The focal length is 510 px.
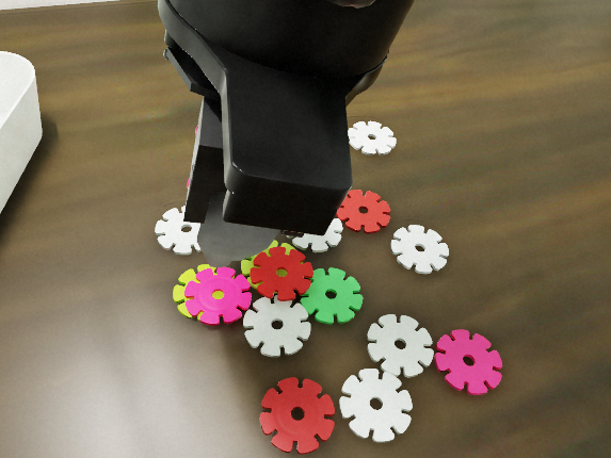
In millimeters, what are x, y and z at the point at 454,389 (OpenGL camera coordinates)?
(68, -74, -235)

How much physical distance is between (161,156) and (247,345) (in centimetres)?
13.5

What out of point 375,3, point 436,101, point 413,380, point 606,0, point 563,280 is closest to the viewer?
point 375,3

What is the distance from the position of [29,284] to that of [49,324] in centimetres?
2.5

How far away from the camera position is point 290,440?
211 mm

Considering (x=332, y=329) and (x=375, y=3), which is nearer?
(x=375, y=3)

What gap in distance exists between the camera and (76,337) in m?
0.232

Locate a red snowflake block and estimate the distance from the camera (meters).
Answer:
[294, 278], 0.258 meters

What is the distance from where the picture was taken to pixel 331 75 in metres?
0.131

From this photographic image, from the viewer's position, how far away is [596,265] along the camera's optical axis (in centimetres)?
29.1

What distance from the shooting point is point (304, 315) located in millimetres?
248

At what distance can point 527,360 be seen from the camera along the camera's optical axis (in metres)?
0.248

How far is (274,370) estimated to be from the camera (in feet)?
0.761

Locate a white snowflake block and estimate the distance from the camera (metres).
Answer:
[267,338], 0.239 metres

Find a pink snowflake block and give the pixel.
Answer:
(232,294)

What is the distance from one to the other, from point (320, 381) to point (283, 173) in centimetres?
15.0

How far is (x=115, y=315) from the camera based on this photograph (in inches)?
9.47

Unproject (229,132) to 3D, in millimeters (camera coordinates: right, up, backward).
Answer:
(-16, 20, -107)

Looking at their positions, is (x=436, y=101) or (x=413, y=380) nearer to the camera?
(x=413, y=380)
